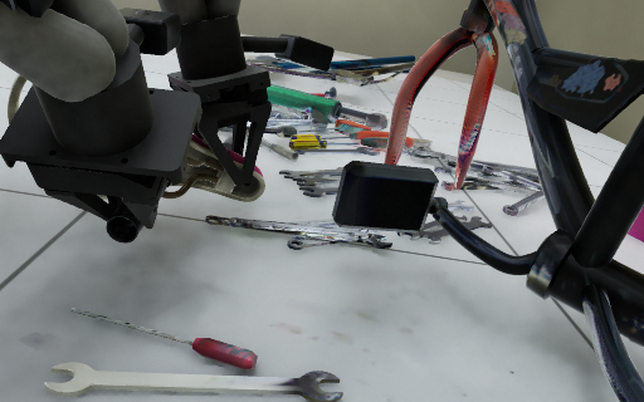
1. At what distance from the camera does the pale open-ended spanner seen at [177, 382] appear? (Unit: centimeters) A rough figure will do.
30
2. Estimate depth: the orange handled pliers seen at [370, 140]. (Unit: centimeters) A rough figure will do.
91
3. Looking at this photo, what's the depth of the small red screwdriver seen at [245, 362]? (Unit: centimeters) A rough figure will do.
32
